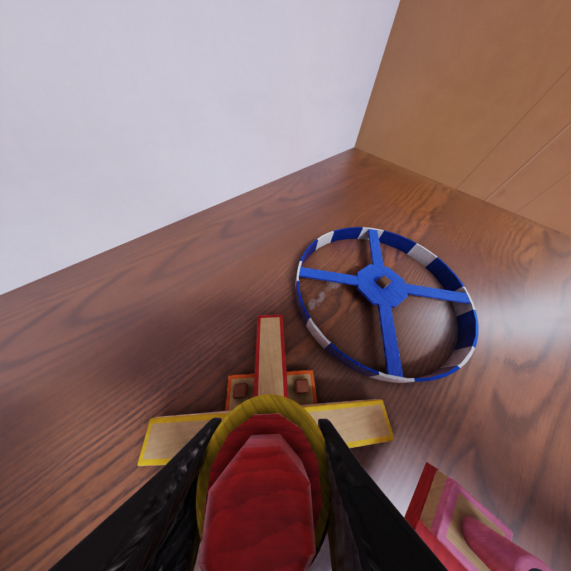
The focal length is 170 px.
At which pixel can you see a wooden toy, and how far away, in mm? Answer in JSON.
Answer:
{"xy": [248, 480], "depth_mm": 42}

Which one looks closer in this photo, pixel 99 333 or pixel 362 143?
pixel 99 333

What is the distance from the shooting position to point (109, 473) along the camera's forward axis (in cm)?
15.8

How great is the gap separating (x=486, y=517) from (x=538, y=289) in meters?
0.390

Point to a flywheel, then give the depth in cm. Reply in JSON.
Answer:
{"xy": [391, 289], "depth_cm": 24.7}

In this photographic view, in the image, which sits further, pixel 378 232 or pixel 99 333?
pixel 378 232

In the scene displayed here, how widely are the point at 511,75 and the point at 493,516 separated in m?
0.652

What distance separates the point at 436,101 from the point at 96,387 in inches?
32.24

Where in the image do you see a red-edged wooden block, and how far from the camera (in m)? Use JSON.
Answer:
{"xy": [271, 368], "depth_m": 0.171}

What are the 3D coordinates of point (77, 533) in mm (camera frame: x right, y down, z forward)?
(-169, 203, 139)

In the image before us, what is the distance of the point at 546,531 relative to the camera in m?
0.150

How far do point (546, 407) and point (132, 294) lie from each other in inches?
21.73

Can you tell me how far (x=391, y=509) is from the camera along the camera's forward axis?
0.154ft

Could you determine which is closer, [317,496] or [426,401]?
[317,496]

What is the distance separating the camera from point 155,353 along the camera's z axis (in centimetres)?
21.3

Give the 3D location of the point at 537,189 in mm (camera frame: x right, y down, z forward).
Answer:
(545, -208, 369)

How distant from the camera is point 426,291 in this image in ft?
0.815

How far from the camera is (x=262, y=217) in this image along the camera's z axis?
36.4cm

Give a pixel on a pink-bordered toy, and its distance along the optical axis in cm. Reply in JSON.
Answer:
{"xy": [468, 518], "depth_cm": 9.9}

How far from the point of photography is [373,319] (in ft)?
0.819

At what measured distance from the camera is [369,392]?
0.658 feet
